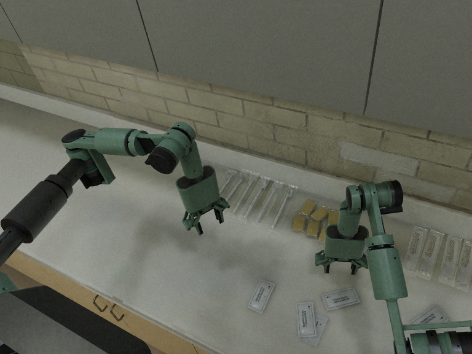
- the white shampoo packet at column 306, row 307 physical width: 0.05 m
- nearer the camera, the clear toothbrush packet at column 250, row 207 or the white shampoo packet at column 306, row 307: the white shampoo packet
